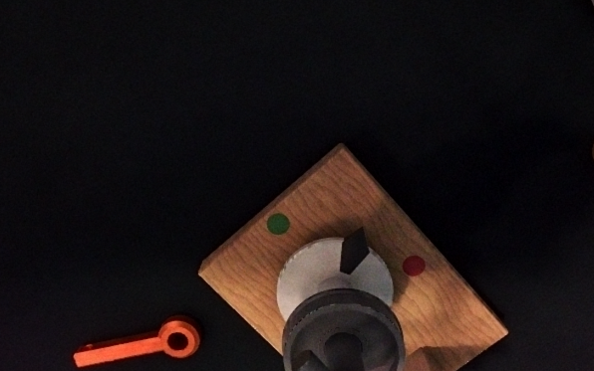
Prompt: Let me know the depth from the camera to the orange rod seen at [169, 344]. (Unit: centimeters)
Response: 32.6

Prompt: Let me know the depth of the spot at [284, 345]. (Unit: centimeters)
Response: 23.2

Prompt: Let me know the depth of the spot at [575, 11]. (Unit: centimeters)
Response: 28.0

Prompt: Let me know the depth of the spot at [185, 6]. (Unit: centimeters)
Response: 28.0

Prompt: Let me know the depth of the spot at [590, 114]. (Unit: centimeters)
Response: 29.6

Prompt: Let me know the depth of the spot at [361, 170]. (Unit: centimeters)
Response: 28.7

